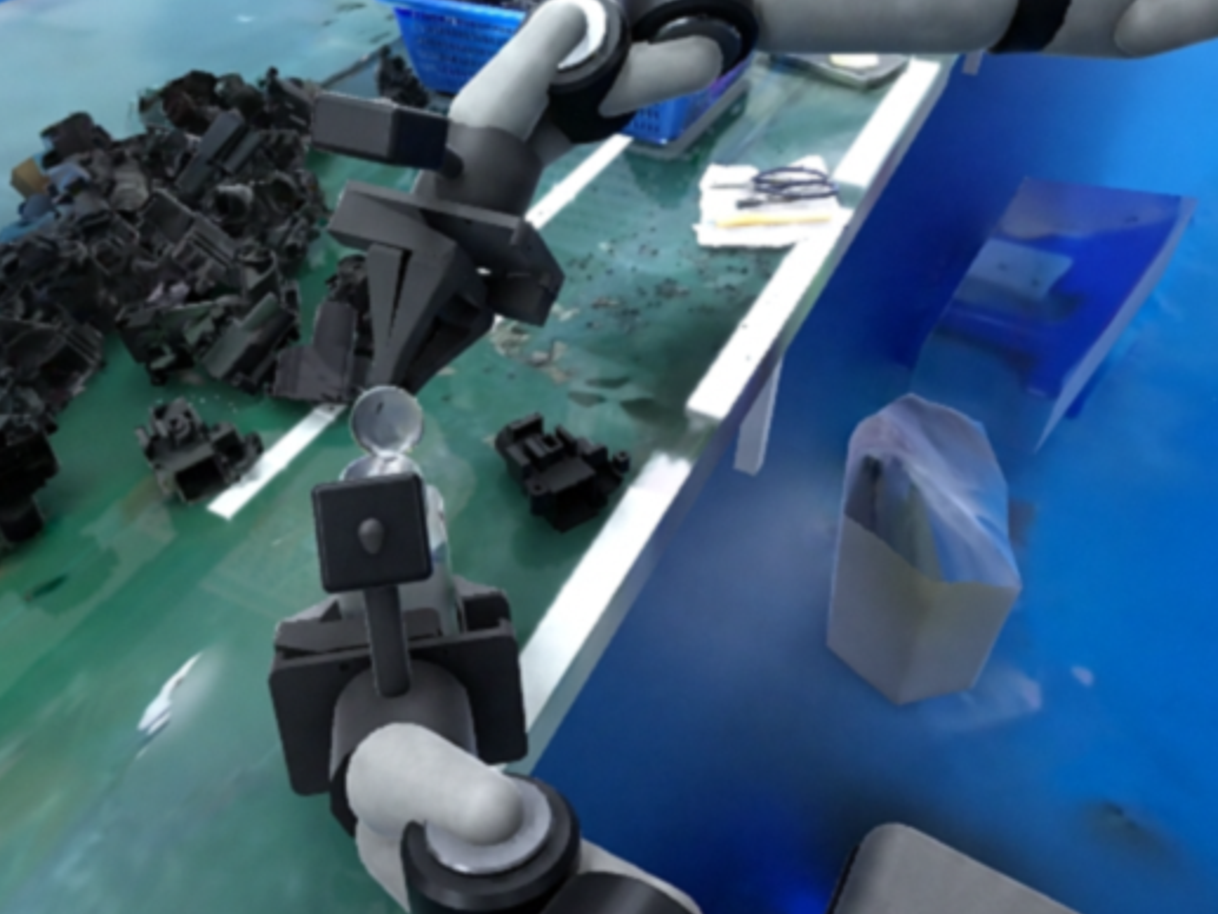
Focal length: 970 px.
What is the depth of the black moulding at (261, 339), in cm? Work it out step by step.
Actual size ≈ 7.0 cm
Endpoints: (226, 382), (288, 306)
Size in the image = √((288 - 226)² + (382 - 306)²) = 98 px
Distance = focal length × actual size / size in the image = 970 × 7.0 / 98 = 69.3 cm
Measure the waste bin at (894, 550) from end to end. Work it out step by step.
Actual size ≈ 40.8 cm
Endpoints: (912, 701), (948, 407)
Size in the image = √((948 - 912)² + (701 - 407)²) = 296 px
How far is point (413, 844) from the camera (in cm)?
30.5
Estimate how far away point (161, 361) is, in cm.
67.9
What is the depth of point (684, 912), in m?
0.27
